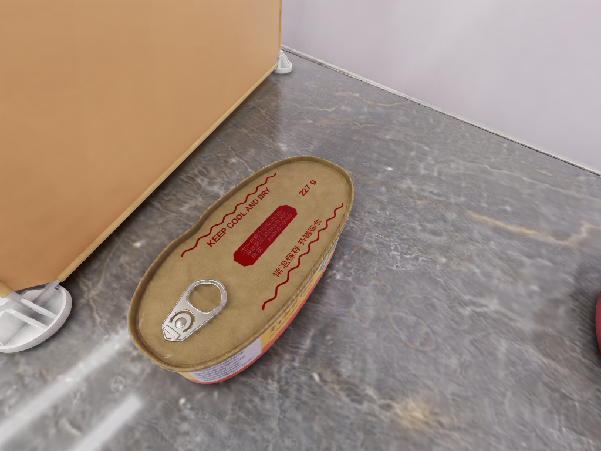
(1) Depth estimate for the oval canned food at (269, 253), please. Measure in metres. Roughly is fine.
Solution: 0.14 metres
(2) What's the distance from my viewpoint to the point at (262, 225)? Measure in metres. Roughly is fine.
Solution: 0.15 metres
(3) What's the camera's distance to the point at (84, 271)? Measure in metres. Roughly is fine.
Solution: 0.17 metres
(4) The point at (414, 208): less than 0.1 metres from camera? True or false?
Solution: false
